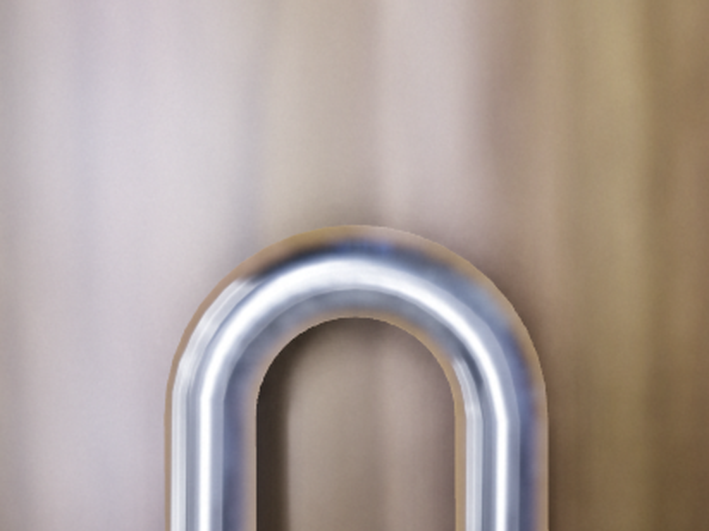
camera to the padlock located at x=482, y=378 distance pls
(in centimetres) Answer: 9.9
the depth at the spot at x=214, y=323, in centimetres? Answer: 9.9
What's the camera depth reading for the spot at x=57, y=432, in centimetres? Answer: 11.5
